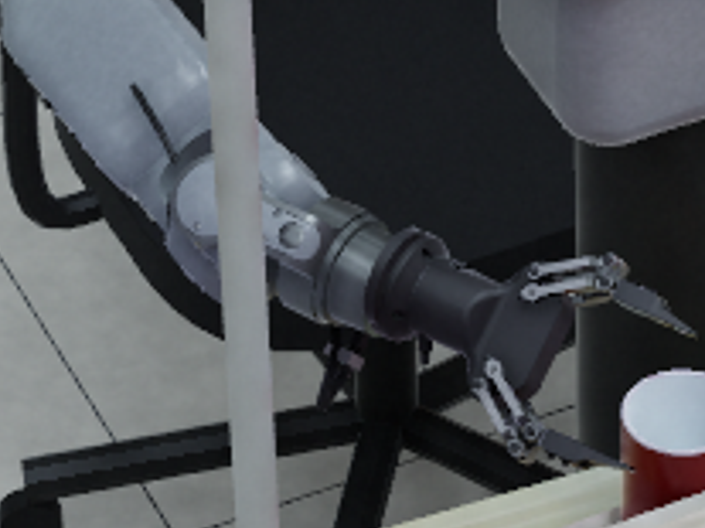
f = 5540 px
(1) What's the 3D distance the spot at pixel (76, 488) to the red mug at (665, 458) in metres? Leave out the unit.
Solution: 1.24
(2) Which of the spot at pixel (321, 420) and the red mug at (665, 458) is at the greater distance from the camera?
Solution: spot at pixel (321, 420)
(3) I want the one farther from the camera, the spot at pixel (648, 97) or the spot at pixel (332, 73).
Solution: spot at pixel (332, 73)
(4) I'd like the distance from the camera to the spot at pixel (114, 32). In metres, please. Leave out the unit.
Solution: 3.49
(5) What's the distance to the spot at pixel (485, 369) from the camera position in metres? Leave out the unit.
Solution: 3.34
